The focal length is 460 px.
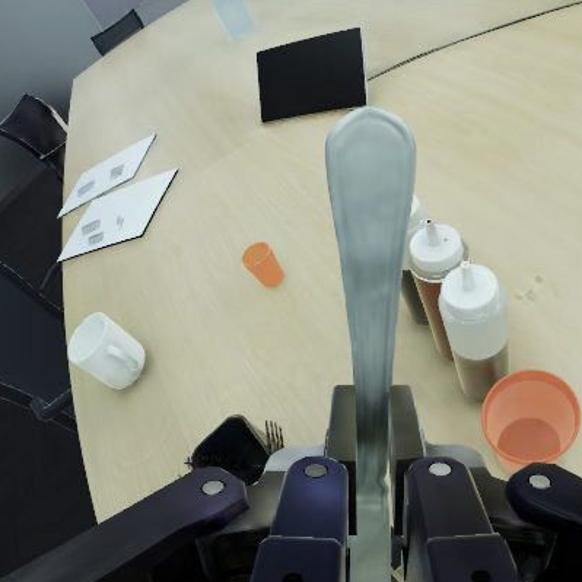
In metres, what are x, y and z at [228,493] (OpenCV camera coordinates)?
(-0.012, 0.035, 0.073)

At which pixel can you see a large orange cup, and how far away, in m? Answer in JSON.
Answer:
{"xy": [527, 429], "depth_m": 0.350}

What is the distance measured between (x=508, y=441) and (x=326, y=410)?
188 mm

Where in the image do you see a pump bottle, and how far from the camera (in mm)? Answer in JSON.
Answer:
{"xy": [234, 8], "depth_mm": 1411}

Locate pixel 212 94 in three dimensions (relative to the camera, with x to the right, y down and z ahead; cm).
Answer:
(-23.5, -56.0, 121.1)

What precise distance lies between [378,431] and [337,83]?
2.698ft

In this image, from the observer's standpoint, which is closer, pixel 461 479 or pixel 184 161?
pixel 461 479

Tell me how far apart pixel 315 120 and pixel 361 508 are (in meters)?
0.82

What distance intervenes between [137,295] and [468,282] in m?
0.59

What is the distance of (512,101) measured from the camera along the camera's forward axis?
2.117ft

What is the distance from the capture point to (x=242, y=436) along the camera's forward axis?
0.39 meters

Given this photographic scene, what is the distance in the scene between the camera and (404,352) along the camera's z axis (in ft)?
1.51

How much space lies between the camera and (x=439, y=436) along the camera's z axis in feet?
1.27

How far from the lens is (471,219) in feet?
1.73

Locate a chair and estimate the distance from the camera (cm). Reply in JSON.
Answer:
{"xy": [19, 331], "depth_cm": 100.7}

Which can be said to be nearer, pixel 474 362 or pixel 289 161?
pixel 474 362

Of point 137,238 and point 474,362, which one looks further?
point 137,238

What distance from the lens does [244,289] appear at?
0.63 m

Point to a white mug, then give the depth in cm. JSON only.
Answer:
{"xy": [111, 347], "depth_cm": 56.0}

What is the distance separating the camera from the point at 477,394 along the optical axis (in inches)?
14.59

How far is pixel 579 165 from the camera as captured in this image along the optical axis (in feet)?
1.66
